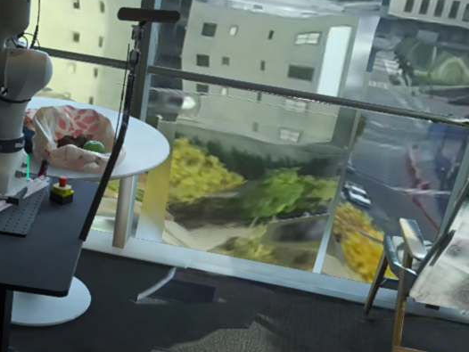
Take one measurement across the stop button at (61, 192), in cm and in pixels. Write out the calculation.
Actual span ~ 8.5 cm
Endpoints: (60, 204), (63, 176)
Span in the image = sqrt((63 - 60)**2 + (204 - 176)**2) = 28 px
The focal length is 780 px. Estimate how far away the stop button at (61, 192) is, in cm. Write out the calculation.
Distance = focal length * actual span / span in the image = 780 * 8.5 / 28 = 236.8 cm
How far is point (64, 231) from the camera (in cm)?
218.1
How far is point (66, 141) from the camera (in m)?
2.751
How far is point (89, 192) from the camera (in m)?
2.458
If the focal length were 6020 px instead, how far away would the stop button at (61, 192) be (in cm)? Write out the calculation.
Distance = focal length * actual span / span in the image = 6020 * 8.5 / 28 = 1827.5 cm
